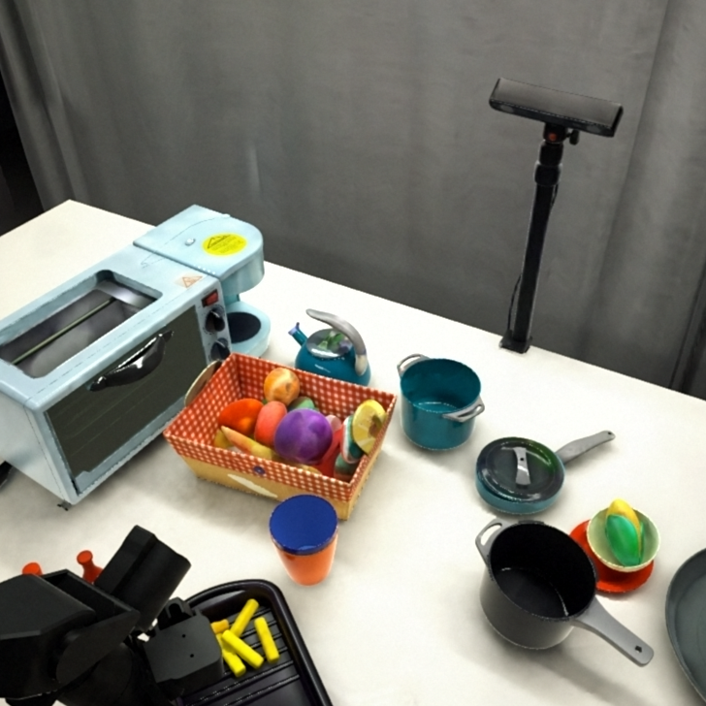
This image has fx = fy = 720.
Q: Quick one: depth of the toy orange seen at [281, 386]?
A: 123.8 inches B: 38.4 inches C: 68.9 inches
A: B
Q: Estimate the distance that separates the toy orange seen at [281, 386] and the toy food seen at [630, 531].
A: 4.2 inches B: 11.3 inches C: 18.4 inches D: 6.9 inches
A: C
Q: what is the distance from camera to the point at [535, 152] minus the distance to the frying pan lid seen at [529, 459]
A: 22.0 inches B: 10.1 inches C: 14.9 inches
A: A
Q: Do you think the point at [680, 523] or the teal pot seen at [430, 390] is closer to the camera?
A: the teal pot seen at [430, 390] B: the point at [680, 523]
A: B
